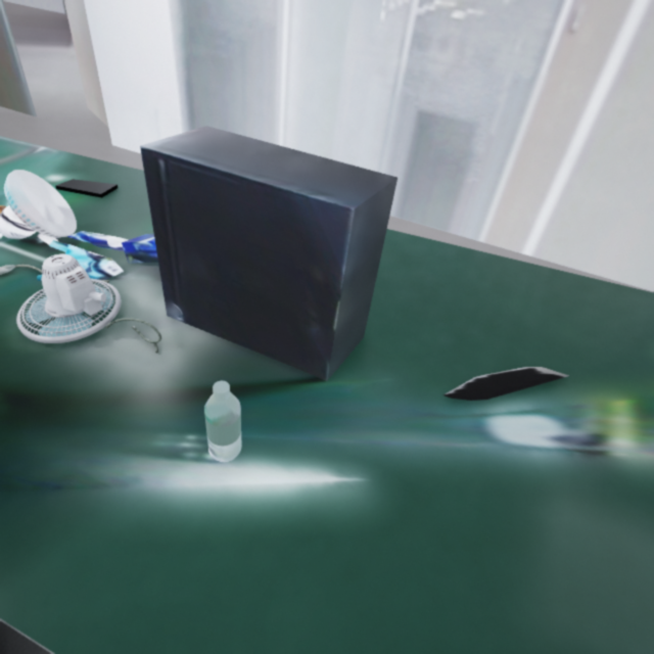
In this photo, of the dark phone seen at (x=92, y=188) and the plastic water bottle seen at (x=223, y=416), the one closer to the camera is the plastic water bottle.
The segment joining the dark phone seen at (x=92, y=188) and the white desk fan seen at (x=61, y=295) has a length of 0.771 meters.
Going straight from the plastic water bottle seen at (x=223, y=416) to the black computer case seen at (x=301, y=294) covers 0.290 meters.
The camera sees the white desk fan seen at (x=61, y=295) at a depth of 0.979 meters.
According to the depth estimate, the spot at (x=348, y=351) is 1.074 meters from the camera.
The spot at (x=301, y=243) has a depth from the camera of 0.830 meters.
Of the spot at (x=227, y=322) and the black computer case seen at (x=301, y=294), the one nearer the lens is the black computer case seen at (x=301, y=294).
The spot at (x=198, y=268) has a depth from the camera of 0.982 meters.
